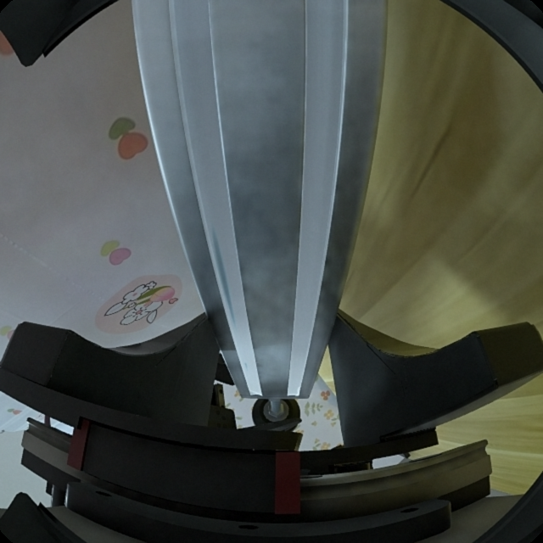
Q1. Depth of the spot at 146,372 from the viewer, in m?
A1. It's 0.061 m away.

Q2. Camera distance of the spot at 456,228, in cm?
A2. I'd estimate 12.2 cm.

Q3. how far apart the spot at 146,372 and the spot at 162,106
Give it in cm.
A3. About 6.9 cm.

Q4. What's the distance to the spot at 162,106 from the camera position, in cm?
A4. 5.1 cm from the camera.

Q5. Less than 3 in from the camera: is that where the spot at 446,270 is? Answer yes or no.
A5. no

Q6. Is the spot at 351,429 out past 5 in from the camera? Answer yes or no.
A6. no

